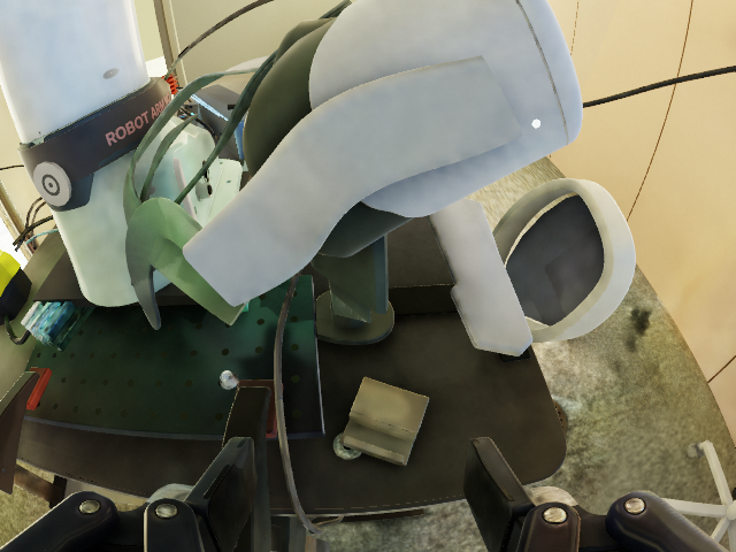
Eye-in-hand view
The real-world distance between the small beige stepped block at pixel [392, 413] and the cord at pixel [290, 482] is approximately 74 millimeters.
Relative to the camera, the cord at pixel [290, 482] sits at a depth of 156 millimeters.
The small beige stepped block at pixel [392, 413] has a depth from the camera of 199 millimeters.
